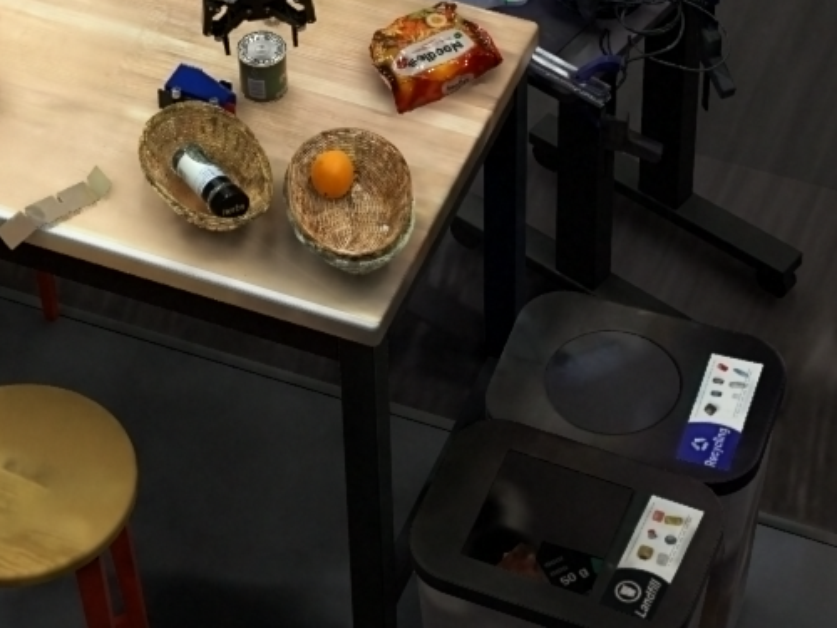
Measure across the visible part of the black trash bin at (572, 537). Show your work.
Actual size ≈ 40.1 cm
Edge pixels: (426, 491), (706, 580)
Apparent size = √((706 - 426)² + (580 - 491)²) = 294 px
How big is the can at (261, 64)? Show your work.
Actual size ≈ 9.9 cm
Edge pixels: (260, 30), (264, 103)
Apparent size = √((264 - 260)² + (103 - 30)²) = 73 px
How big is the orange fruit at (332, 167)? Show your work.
Actual size ≈ 6.0 cm
Edge pixels: (332, 151), (332, 197)
Apparent size = 197 - 151 = 46 px
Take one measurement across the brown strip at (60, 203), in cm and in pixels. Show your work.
Actual size ≈ 16.2 cm
Edge pixels: (1, 238), (107, 177)
Apparent size = √((107 - 1)² + (238 - 177)²) = 122 px
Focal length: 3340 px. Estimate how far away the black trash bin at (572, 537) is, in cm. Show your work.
Distance = focal length × actual size / apparent size = 3340 × 40.1 / 294 = 455.6 cm
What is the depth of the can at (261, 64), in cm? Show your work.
Distance = focal length × actual size / apparent size = 3340 × 9.9 / 73 = 453.0 cm
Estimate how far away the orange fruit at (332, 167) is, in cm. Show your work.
Distance = focal length × actual size / apparent size = 3340 × 6.0 / 46 = 435.7 cm
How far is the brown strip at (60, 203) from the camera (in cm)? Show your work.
Distance = focal length × actual size / apparent size = 3340 × 16.2 / 122 = 443.5 cm
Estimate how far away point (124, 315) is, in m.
5.597
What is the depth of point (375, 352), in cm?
430.1
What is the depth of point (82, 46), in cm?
461.5
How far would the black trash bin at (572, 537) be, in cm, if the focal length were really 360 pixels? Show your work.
Distance = focal length × actual size / apparent size = 360 × 40.1 / 294 = 49.1 cm
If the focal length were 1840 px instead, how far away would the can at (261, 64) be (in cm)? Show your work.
Distance = focal length × actual size / apparent size = 1840 × 9.9 / 73 = 249.5 cm
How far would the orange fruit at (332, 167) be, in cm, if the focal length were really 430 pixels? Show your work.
Distance = focal length × actual size / apparent size = 430 × 6.0 / 46 = 56.1 cm
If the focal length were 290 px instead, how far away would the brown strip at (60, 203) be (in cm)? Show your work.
Distance = focal length × actual size / apparent size = 290 × 16.2 / 122 = 38.5 cm
